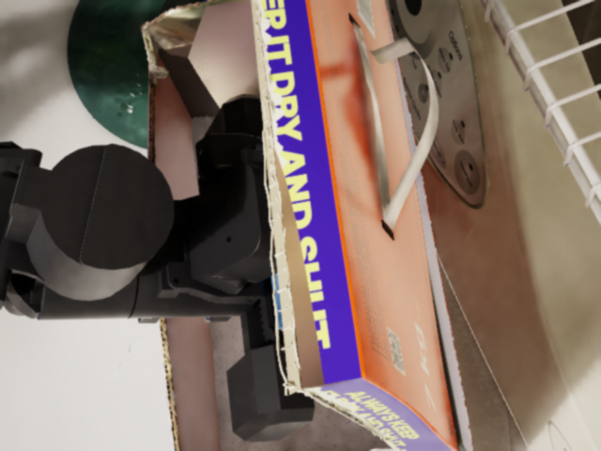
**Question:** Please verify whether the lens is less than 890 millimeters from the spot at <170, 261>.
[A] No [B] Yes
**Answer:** [B] Yes

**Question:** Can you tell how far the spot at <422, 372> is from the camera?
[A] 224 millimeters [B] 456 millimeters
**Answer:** [B] 456 millimeters

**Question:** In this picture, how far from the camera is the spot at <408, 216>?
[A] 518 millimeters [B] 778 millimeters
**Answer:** [A] 518 millimeters

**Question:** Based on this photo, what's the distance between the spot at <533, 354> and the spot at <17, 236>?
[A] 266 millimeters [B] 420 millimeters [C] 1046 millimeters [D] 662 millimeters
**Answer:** [B] 420 millimeters

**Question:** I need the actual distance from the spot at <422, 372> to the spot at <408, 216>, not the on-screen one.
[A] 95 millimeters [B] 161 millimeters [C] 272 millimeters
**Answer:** [A] 95 millimeters

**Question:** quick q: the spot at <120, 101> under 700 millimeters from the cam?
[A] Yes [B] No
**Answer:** [B] No

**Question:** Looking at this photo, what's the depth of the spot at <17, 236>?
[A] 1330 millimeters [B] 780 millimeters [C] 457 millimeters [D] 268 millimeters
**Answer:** [C] 457 millimeters

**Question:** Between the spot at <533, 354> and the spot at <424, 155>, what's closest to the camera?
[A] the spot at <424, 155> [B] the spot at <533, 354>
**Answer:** [A] the spot at <424, 155>

